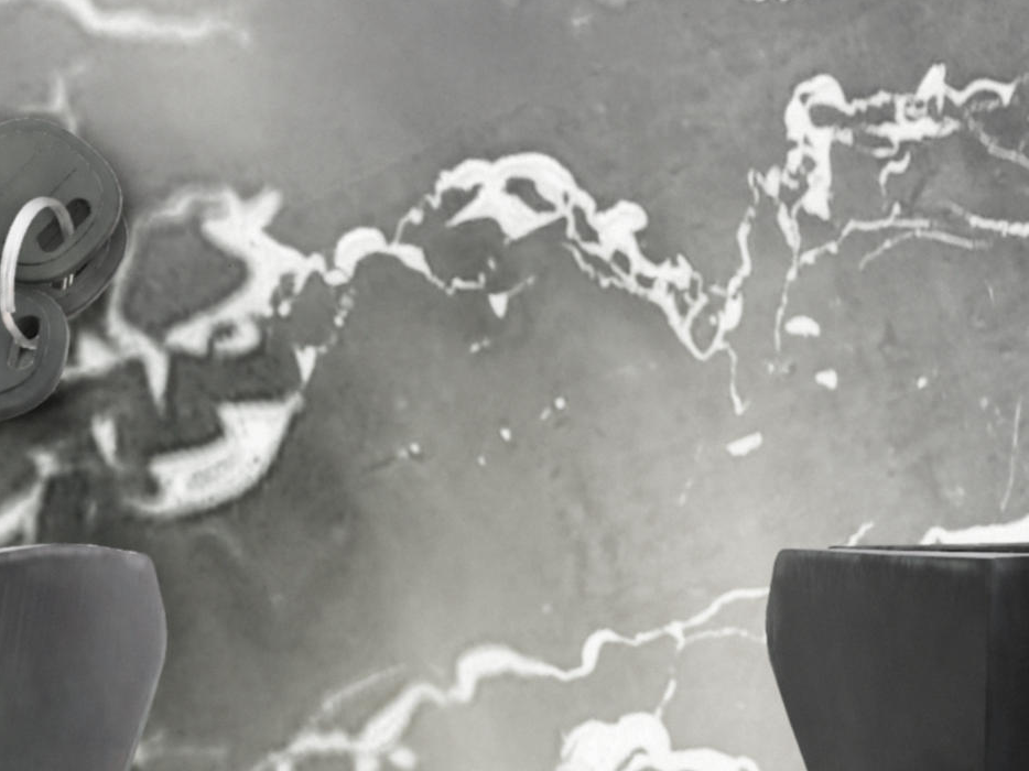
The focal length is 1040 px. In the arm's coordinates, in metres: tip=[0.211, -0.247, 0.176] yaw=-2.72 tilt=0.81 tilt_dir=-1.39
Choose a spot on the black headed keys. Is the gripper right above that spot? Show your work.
Black headed keys: pixel (6, 250)
Spot straight below the gripper: (343, 535)
Gap right in the image ≈ -0.054 m
Gap up in the image ≈ 0.040 m
Image right, in the arm's axes = (cos(yaw), sin(yaw)) = (cos(-2.72), sin(-2.72)) = (-0.912, -0.409)
Image up, in the arm's axes = (-sin(yaw), cos(yaw)) = (0.409, -0.912)
Move = gap right × image right + gap up × image up = -0.054 × (-0.912, -0.409) + 0.040 × (0.409, -0.912) = (0.066, -0.014) m
Goal = tip + move = (0.211, -0.247) + (0.066, -0.014) = (0.277, -0.261) m
Length of the move = √(0.066² + (-0.014)²) = 0.067 m
Lined up (within 0.02 m)? 0.067 ≥ 0.02, so no
